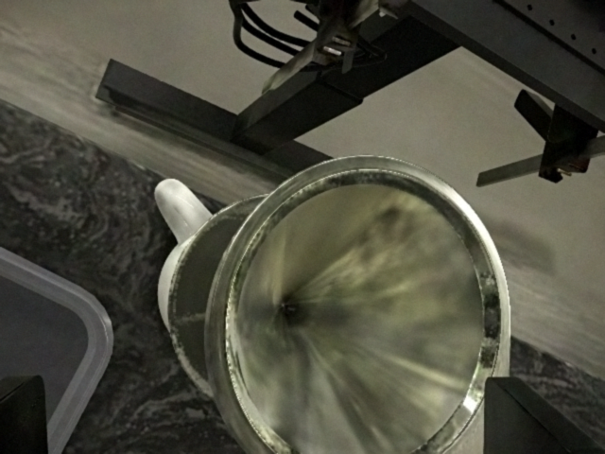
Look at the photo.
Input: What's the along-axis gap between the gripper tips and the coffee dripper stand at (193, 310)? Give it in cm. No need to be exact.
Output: Approximately 12 cm.
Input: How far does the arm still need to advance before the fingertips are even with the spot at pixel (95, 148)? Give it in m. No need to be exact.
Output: 0.20 m from the fingertips.
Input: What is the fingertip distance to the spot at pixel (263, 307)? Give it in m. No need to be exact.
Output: About 0.10 m.
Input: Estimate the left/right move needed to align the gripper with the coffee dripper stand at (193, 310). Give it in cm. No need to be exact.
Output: I'd say 4 cm to the left.
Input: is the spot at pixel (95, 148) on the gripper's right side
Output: No.
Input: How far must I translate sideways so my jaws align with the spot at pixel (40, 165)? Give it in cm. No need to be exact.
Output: 13 cm to the left to line up with the spot at pixel (40, 165).
